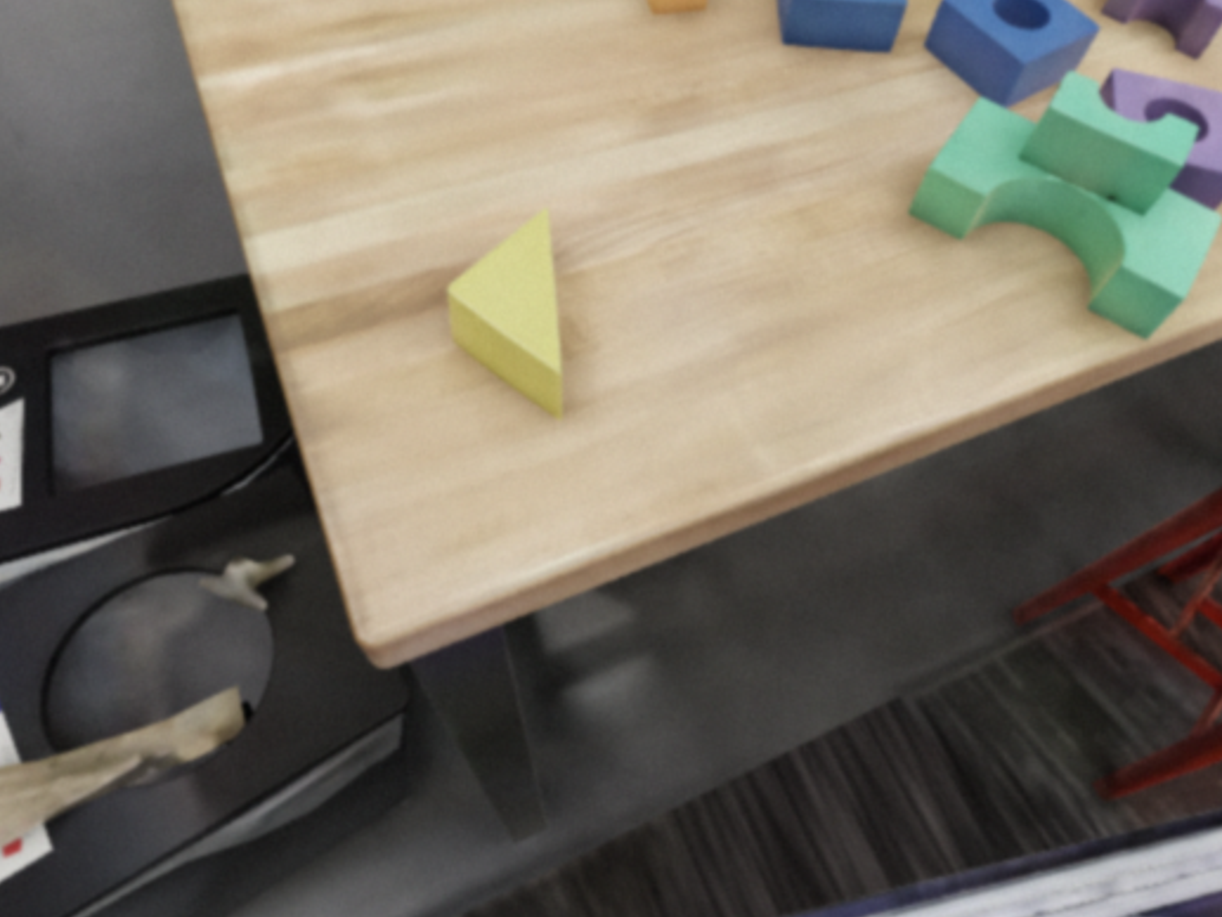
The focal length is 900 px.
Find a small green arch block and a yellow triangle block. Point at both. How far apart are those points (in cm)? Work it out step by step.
Small green arch block: pixel (1107, 138), depth ≈ 47.5 cm
Yellow triangle block: pixel (521, 355), depth ≈ 41.9 cm
Difference across the image ≈ 32.2 cm
Depth difference = 47.5 − 41.9 = 5.6 cm
Straight-line distance = √(difference across the image² + depth difference²) = √(32.2² + 5.6²) = 32.7 cm
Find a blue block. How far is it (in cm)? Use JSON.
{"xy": [984, 46], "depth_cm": 57.3}
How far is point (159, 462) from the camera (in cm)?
112.2
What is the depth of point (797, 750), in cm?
133.0
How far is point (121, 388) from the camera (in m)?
1.071
